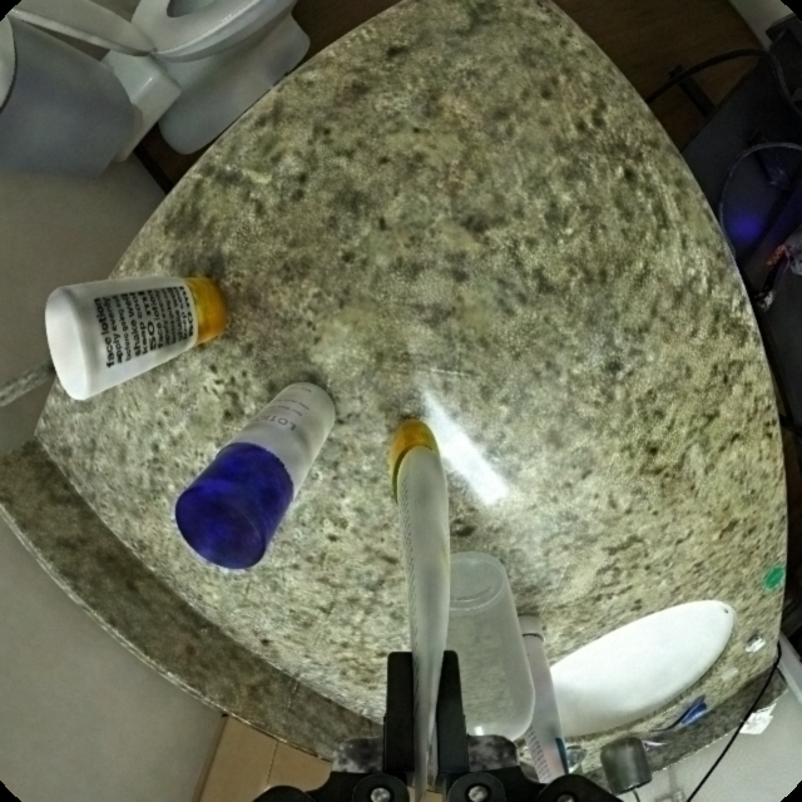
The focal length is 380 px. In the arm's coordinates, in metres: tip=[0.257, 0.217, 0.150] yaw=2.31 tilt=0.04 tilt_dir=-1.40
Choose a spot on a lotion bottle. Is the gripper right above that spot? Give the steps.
Lotion bottle: pixel (292, 416)
Where the gripper would land: (419, 503)
Gap right in the picture ≈ -0.061 m
Gap up in the picture ≈ 0.042 m
Picture right, in the arm's axes = (cos(yaw), sin(yaw)) = (cos(2.31), sin(2.31)) = (-0.674, 0.739)
Picture up, in the arm's axes = (-sin(yaw), cos(yaw)) = (-0.739, -0.674)
Move = gap right * picture right + gap up * picture up = -0.061 * (-0.674, 0.739) + 0.042 * (-0.739, -0.674) = (0.010, -0.073) m
New position = tip + move = (0.257, 0.217) + (0.010, -0.073) = (0.267, 0.144) m
Distance to move = sqrt(0.010^2 + (-0.073)^2) = 0.074 m
Lined up (within 0.02 m)? 0.074 >= 0.02, so no
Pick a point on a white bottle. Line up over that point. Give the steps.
White bottle: pixel (123, 337)
Where the gripper would land: (419, 503)
Gap right in the picture ≈ -0.115 m
Gap up in the picture ≈ 0.090 m
Picture right, in the arm's axes = (cos(yaw), sin(yaw)) = (cos(2.31), sin(2.31)) = (-0.674, 0.739)
Picture up, in the arm's axes = (-sin(yaw), cos(yaw)) = (-0.739, -0.674)
Move = gap right * picture right + gap up * picture up = -0.115 * (-0.674, 0.739) + 0.090 * (-0.739, -0.674) = (0.011, -0.146) m
New position = tip + move = (0.257, 0.217) + (0.011, -0.146) = (0.268, 0.071) m
Distance to move = sqrt(0.011^2 + (-0.146)^2) = 0.146 m
Lined up to begin with (within 0.02 m)? 0.146 >= 0.02, so no
